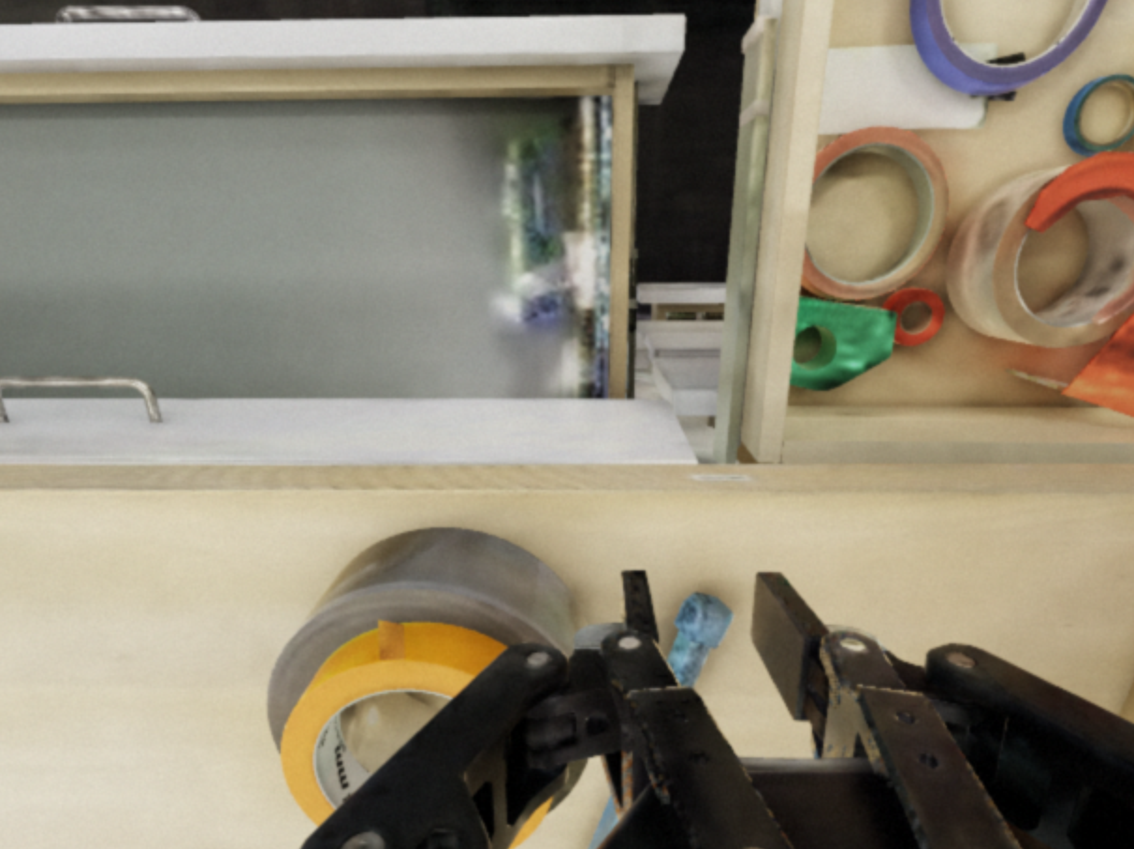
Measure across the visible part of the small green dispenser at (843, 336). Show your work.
Real span ≈ 5.0 cm
Endpoints: (836, 388), (849, 303)
Span in the image = sqrt((849 - 836)^2 + (388 - 303)^2) = 86 px
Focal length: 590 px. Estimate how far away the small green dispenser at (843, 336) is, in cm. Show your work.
Depth = focal length * real span / span in the image = 590 * 5.0 / 86 = 34.3 cm
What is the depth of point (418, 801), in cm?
8.1
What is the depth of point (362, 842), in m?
0.07
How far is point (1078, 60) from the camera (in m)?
0.32
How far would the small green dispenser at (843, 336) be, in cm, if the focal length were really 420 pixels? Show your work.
Depth = focal length * real span / span in the image = 420 * 5.0 / 86 = 24.4 cm
